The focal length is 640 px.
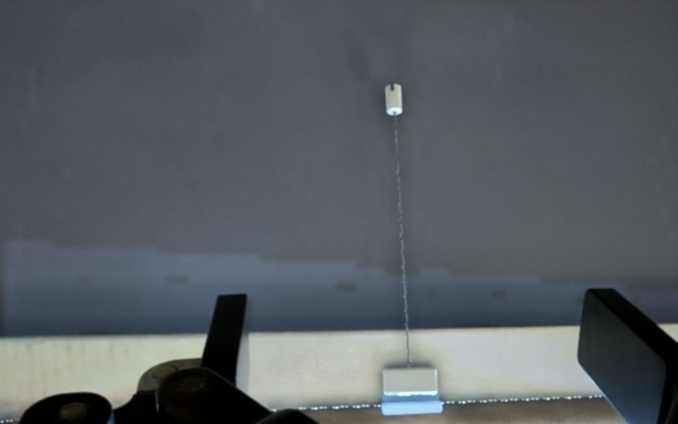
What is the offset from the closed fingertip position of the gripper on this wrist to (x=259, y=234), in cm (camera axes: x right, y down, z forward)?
(-8.2, -0.7, 33.0)

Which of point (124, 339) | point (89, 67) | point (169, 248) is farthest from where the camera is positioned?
point (89, 67)

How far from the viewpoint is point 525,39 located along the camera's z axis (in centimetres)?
57.7

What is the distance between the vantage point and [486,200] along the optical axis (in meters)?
0.528

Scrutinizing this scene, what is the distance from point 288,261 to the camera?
0.500 meters

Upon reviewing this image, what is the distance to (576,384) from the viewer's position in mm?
472

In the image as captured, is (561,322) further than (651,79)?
No

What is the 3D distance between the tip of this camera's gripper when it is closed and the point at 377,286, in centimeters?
32.7

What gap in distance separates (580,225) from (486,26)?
196 mm

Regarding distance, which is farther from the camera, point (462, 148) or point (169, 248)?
point (462, 148)

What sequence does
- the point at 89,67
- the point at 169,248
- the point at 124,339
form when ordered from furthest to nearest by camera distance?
the point at 89,67 → the point at 169,248 → the point at 124,339

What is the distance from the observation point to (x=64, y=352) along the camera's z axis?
0.450 m

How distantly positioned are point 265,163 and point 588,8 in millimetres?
333

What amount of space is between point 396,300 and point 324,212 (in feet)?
0.296

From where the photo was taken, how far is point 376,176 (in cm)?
52.7

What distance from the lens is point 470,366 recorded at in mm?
470

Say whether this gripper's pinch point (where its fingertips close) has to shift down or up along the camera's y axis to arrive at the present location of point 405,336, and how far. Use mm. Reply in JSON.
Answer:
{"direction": "down", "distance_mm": 67}

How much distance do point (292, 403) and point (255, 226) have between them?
5.45 inches

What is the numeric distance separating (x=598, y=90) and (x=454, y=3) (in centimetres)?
15.0

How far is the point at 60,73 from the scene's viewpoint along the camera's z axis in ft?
1.746

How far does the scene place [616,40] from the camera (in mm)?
585

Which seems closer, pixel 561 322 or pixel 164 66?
pixel 561 322

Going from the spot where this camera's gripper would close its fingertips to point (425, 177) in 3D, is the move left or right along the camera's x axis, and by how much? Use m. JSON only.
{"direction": "right", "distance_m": 0.053}

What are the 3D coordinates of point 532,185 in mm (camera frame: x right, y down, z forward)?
(162, -22, 536)

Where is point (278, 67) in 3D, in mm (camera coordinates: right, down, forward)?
(-52, -124, 550)

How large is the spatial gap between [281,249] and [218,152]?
9.6 centimetres

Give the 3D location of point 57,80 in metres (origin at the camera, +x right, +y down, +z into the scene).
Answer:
(-0.232, -0.108, 0.530)
